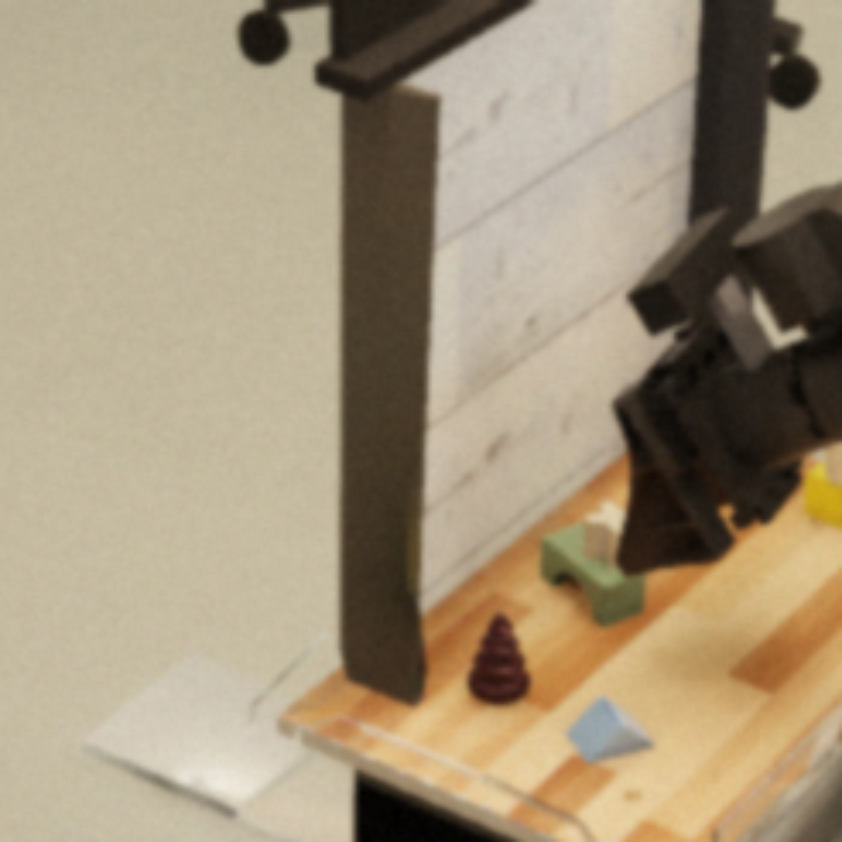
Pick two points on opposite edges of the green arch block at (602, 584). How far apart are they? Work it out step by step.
Actual size ≈ 7.0 cm
Endpoints: (542, 537), (639, 613)
Size in pixels = √((639 - 542)² + (613 - 537)²) = 123 px
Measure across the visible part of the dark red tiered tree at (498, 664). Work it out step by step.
Actual size ≈ 5.0 cm
Endpoints: (498, 613), (498, 704)
Size in pixels = 704 - 613 = 91 px
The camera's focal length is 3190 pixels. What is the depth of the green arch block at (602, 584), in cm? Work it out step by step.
Distance from the camera = focal length · actual size / size in pixels = 3190 · 7.0 / 123 = 181.5 cm
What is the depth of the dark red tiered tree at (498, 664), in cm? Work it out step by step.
Distance from the camera = focal length · actual size / size in pixels = 3190 · 5.0 / 91 = 175.3 cm
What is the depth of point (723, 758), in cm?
169.1
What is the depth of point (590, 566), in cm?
177.9
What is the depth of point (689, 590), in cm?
181.6
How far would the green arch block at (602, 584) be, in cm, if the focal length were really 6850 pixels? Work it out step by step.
Distance from the camera = focal length · actual size / size in pixels = 6850 · 7.0 / 123 = 389.8 cm
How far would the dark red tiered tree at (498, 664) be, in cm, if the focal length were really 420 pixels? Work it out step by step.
Distance from the camera = focal length · actual size / size in pixels = 420 · 5.0 / 91 = 23.1 cm
